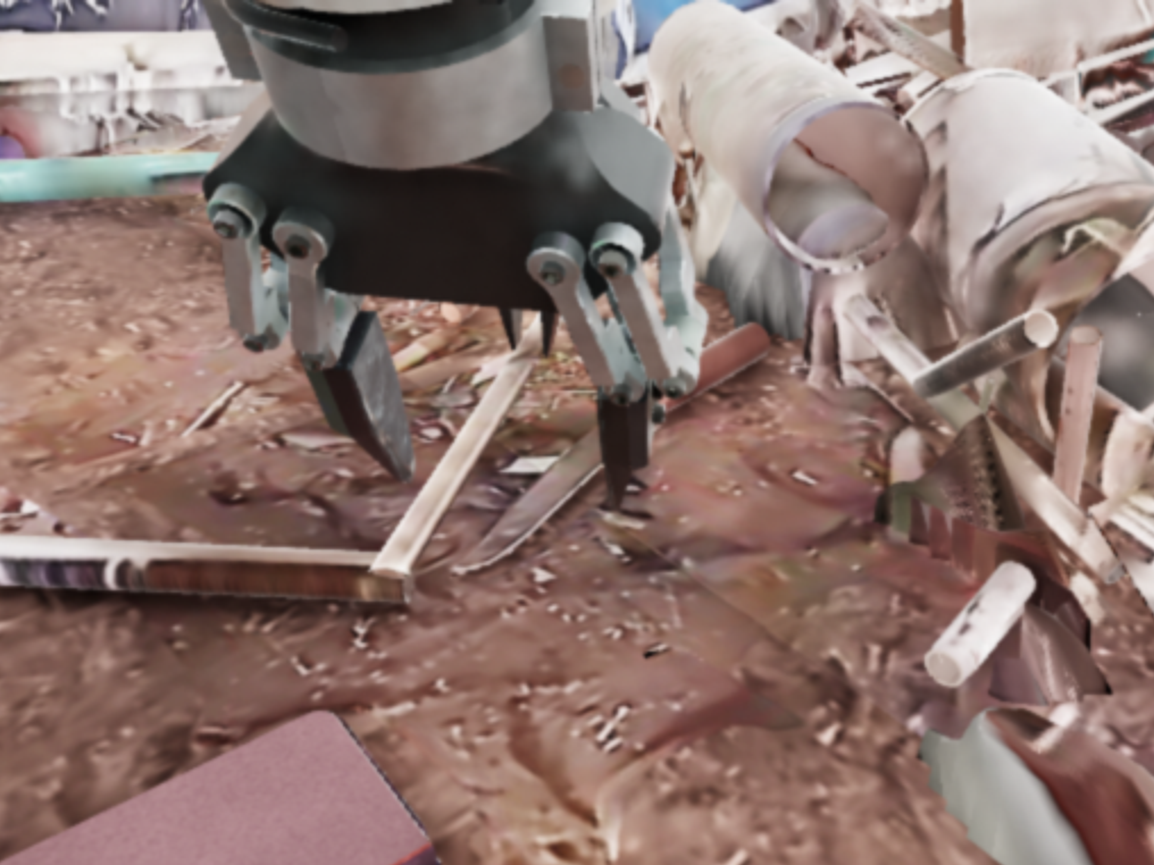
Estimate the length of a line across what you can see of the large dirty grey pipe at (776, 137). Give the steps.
Actual span ≈ 9.1 cm
Edges: (728, 185), (839, 75)
Span in the image = sqrt((839 - 728)^2 + (185 - 75)^2) = 156 px
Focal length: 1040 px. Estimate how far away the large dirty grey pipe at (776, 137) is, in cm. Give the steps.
Depth = focal length * actual span / span in the image = 1040 * 9.1 / 156 = 60.7 cm
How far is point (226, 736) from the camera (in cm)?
39.7
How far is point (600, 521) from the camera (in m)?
0.527
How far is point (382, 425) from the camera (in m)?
0.278
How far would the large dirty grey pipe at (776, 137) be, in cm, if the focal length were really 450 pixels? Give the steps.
Depth = focal length * actual span / span in the image = 450 * 9.1 / 156 = 26.2 cm
